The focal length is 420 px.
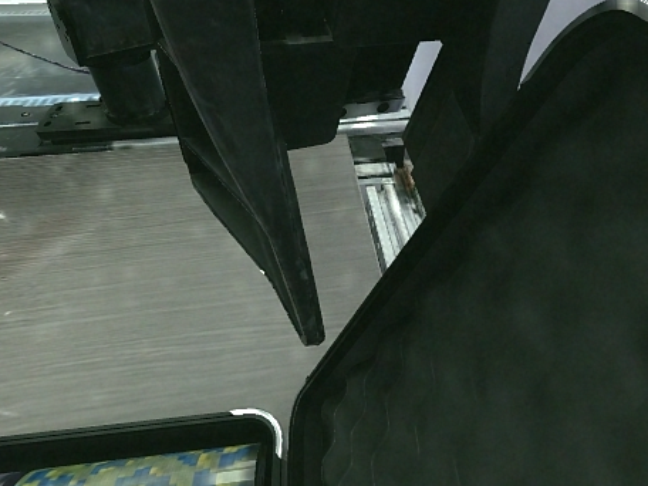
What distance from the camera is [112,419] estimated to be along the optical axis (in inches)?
10.45

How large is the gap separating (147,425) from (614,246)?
0.727 feet

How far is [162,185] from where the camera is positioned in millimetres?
441

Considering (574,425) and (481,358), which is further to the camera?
(481,358)

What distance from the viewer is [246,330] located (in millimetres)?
304

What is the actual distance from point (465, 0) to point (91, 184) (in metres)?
0.416

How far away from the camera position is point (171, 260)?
0.362 meters

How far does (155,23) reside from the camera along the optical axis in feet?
0.357

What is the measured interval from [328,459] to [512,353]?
0.386 ft

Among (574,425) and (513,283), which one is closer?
(574,425)

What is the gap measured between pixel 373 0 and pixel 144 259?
299 millimetres

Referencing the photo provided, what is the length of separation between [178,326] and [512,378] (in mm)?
260

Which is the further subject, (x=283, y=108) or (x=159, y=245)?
(x=159, y=245)

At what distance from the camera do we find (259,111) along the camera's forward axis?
11.1 cm

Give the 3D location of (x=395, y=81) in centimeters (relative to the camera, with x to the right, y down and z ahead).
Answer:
(3.2, -6.9, 18.1)

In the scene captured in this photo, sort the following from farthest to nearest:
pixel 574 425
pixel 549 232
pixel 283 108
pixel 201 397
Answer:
pixel 201 397 → pixel 283 108 → pixel 549 232 → pixel 574 425

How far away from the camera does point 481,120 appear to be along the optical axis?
0.132m

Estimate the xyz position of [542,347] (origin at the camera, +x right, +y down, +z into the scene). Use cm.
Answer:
(5.5, 2.6, 9.7)

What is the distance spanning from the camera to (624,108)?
88 mm

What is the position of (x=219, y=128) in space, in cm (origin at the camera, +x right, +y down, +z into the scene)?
(-2.4, -2.8, 11.0)

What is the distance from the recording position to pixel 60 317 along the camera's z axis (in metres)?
0.327

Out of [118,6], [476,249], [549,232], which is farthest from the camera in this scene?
[118,6]

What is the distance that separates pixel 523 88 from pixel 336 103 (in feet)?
0.250
